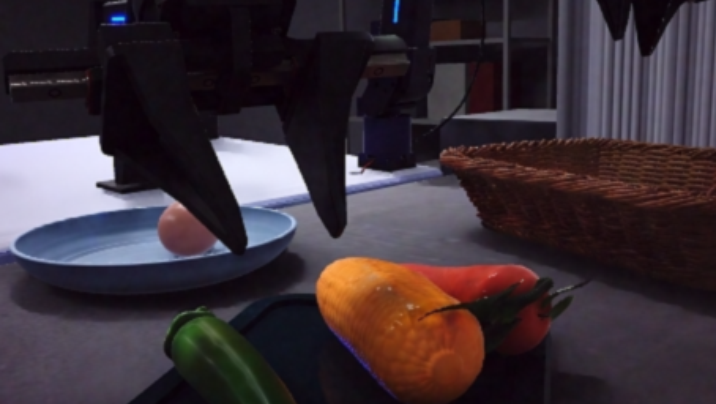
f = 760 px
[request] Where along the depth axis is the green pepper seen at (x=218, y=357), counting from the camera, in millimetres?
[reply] 291 millimetres
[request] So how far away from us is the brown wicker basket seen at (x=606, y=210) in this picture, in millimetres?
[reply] 489 millimetres
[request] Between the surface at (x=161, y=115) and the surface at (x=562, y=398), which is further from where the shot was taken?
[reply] the surface at (x=562, y=398)
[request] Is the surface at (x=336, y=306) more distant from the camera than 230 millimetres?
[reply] yes
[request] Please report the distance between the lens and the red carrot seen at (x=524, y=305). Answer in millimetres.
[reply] 321 millimetres
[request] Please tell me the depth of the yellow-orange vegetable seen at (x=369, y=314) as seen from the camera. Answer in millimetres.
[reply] 306 millimetres
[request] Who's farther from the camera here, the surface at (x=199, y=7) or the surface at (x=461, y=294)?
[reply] the surface at (x=461, y=294)
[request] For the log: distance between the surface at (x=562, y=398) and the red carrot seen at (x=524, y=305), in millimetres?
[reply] 42 millimetres
